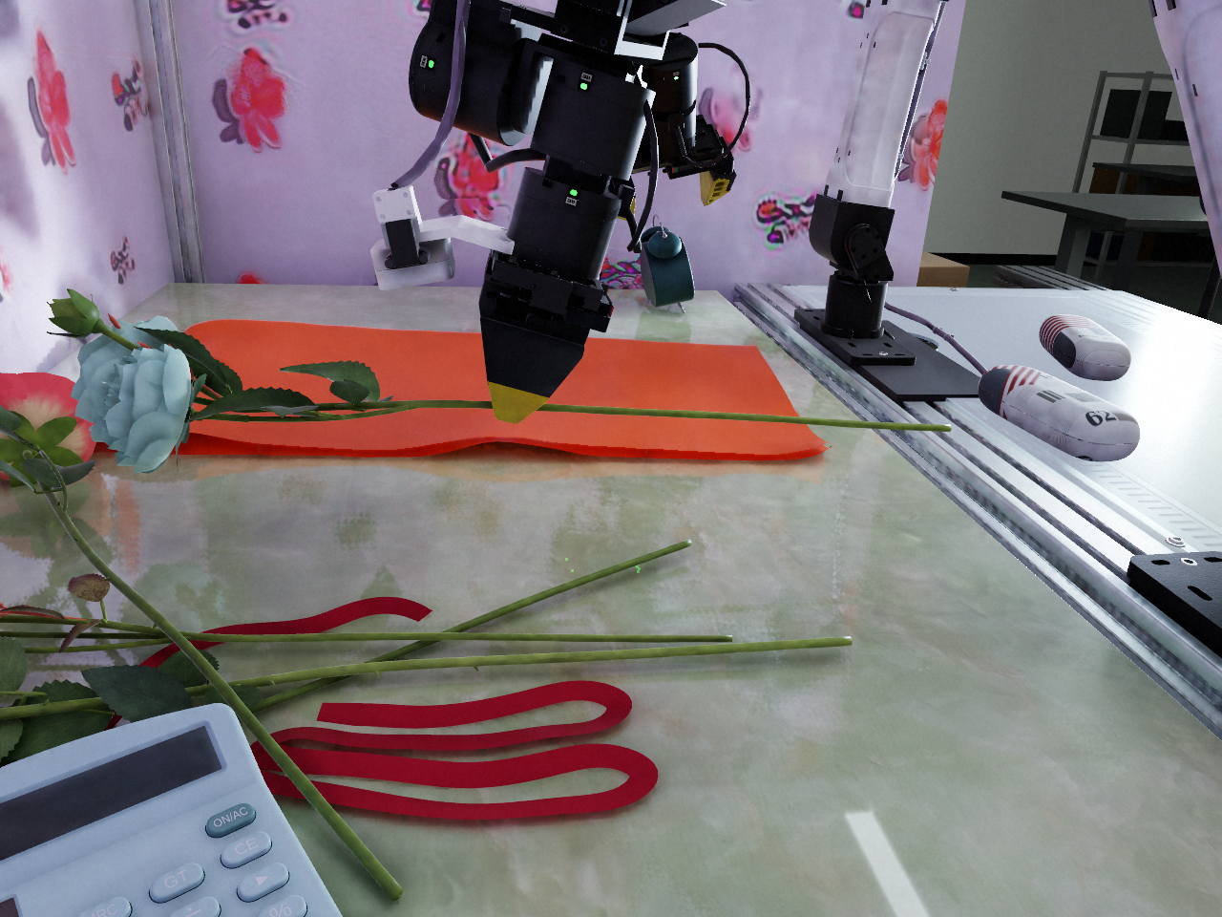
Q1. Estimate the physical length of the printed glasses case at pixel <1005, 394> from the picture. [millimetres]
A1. approx. 151 millimeters

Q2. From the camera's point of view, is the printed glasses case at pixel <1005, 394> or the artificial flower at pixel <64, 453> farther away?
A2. the printed glasses case

